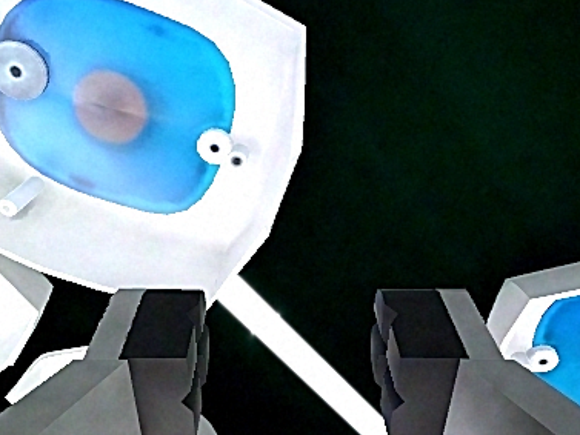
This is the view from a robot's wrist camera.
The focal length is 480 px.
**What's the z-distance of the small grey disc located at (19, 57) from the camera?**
approx. 12.1 cm

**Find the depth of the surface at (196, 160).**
approx. 13.7 cm

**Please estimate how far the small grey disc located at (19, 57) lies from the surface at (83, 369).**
approx. 9.3 cm

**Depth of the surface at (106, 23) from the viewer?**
approx. 11.8 cm

